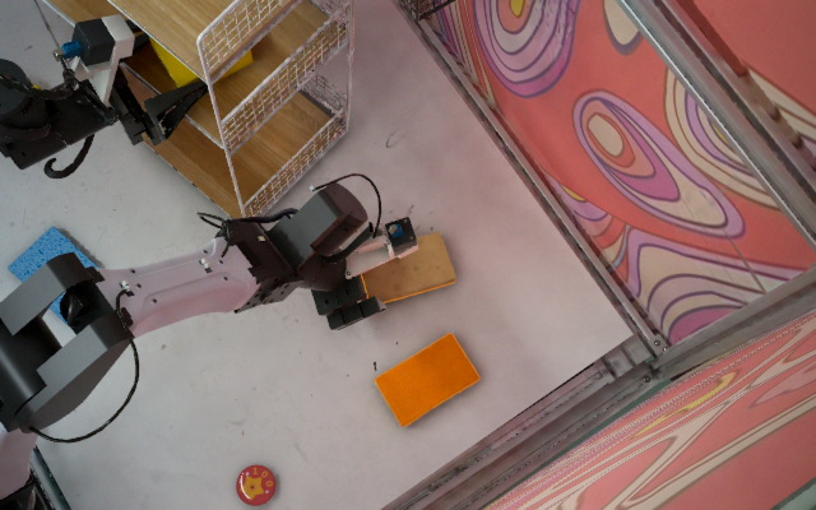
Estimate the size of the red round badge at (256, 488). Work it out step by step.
Actual size ≈ 4.7 cm
Endpoints: (256, 465), (256, 506)
Apparent size = 506 - 465 = 41 px
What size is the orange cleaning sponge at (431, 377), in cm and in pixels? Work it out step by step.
Actual size ≈ 11.4 cm
Endpoints: (387, 404), (466, 356)
Apparent size = √((466 - 387)² + (404 - 356)²) = 92 px
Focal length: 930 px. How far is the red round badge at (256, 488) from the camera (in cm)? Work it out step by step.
Depth = focal length · actual size / apparent size = 930 · 4.7 / 41 = 106.6 cm
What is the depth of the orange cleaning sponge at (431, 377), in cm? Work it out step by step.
Depth = focal length · actual size / apparent size = 930 · 11.4 / 92 = 115.2 cm
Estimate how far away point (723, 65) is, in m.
0.797
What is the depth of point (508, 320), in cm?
118.2
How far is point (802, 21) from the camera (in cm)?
72.0
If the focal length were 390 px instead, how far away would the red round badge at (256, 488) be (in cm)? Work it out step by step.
Depth = focal length · actual size / apparent size = 390 · 4.7 / 41 = 44.7 cm
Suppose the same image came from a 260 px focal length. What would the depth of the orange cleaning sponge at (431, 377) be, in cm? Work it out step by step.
Depth = focal length · actual size / apparent size = 260 · 11.4 / 92 = 32.2 cm
